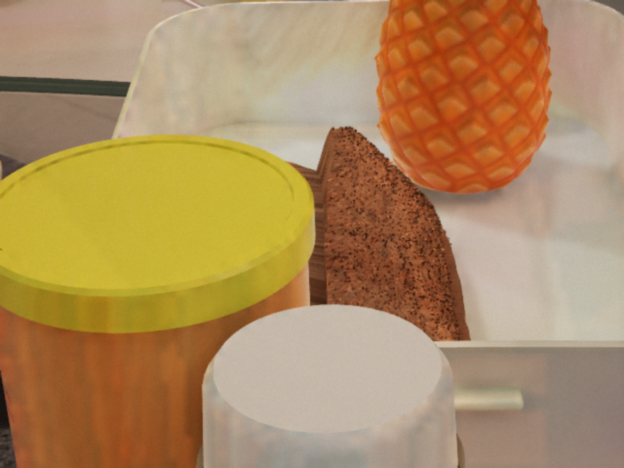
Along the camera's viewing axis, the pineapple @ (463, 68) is 668mm out.
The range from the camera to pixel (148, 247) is 274mm.
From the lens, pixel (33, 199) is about 294mm away.
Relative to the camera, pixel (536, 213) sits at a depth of 701mm.
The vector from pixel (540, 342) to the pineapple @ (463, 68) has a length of 233mm.
